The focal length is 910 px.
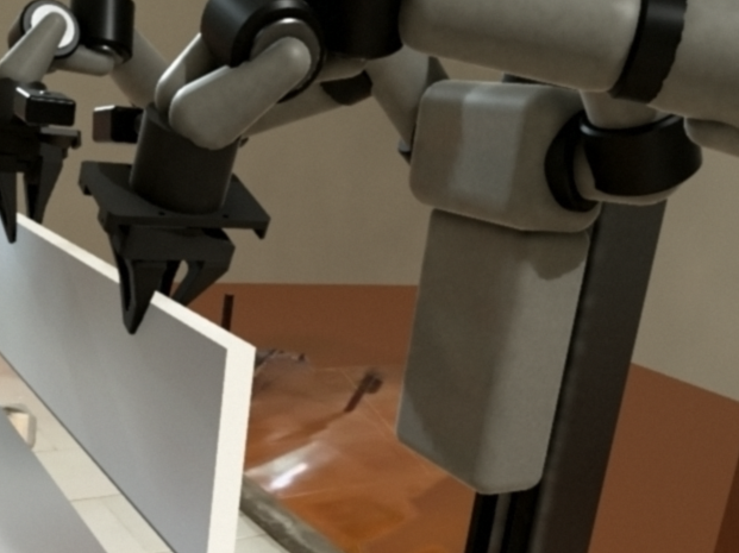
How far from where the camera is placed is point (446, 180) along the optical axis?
3.080 ft

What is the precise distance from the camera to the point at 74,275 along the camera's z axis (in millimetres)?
670

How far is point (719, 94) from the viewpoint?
502mm

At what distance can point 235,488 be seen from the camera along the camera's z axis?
0.485 meters

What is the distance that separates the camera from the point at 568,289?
92.7 cm

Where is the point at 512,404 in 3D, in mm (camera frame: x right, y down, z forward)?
(143, 129, 921)

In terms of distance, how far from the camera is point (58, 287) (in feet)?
2.301

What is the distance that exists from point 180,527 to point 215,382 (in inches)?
3.97

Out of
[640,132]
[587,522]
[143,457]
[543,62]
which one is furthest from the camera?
[587,522]

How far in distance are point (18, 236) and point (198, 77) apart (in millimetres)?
377

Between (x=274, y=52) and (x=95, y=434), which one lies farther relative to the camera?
(x=95, y=434)

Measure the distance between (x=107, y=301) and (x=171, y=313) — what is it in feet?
0.344

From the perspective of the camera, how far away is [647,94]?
0.514m

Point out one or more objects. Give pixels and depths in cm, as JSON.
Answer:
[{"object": "long white strip", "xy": [175, 398], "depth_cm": 51.8}]

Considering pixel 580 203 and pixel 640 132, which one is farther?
pixel 580 203

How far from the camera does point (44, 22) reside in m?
0.817

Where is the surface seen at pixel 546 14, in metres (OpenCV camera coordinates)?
(0.092, -0.137, 0.496)

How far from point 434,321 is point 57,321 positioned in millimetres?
431
